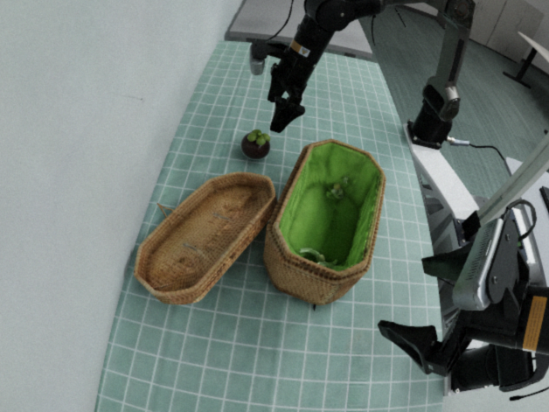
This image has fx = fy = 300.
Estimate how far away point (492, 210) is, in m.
0.450
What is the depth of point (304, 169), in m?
0.497
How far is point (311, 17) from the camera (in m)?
0.399
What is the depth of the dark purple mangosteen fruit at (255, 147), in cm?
61.9
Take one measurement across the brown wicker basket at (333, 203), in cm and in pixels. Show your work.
Physical size ~ 16.3 cm
Edges: (277, 203), (374, 246)
Size in pixels = sqrt((374 - 277)**2 + (246 - 203)**2) = 106 px
